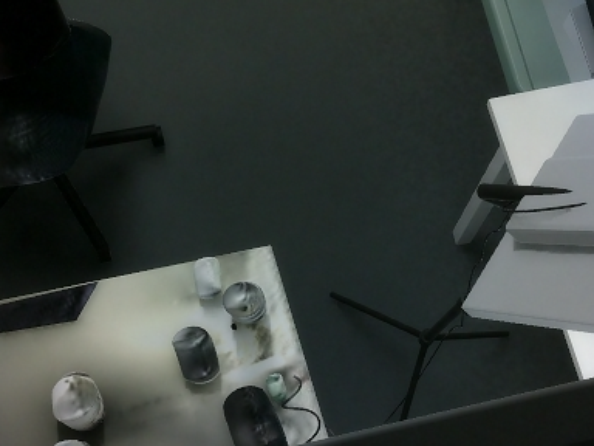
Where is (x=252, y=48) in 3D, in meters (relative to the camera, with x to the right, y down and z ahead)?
(-0.121, -0.477, 3.078)

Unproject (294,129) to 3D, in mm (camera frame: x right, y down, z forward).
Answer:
(-6, -251, 3007)

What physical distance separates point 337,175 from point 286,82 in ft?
0.98

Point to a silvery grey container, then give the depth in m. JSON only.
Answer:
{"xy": [243, 302], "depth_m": 1.949}

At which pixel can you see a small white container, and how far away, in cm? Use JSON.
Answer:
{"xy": [211, 271], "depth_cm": 206.5}

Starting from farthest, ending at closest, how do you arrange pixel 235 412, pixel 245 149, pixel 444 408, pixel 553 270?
pixel 245 149 > pixel 444 408 > pixel 235 412 > pixel 553 270

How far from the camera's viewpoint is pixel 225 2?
10.239 ft

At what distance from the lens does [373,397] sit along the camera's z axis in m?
2.79

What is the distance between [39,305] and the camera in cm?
206.9

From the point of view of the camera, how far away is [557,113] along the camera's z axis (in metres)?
2.23

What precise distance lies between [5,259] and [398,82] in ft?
3.75

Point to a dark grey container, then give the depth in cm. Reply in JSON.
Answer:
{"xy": [201, 356], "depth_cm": 200.2}

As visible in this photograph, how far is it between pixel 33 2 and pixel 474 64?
1333 mm

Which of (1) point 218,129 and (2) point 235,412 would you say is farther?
(1) point 218,129

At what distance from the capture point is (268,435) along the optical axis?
1.94m

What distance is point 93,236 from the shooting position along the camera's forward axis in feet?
9.16

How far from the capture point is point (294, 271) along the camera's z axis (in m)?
2.88

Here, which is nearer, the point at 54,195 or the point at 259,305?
the point at 259,305

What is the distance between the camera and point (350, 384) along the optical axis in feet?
9.16

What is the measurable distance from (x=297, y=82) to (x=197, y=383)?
48.52 inches
